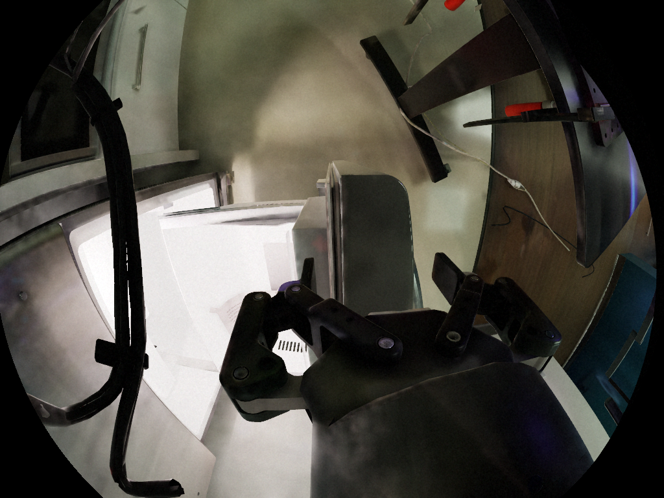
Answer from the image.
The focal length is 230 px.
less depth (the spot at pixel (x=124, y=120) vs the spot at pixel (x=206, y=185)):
the spot at pixel (x=124, y=120)
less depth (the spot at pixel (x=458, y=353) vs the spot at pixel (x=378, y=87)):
the spot at pixel (x=458, y=353)
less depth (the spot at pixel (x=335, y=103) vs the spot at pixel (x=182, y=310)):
the spot at pixel (x=335, y=103)
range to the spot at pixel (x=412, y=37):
24 inches
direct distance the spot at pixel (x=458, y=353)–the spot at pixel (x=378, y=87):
37 inches
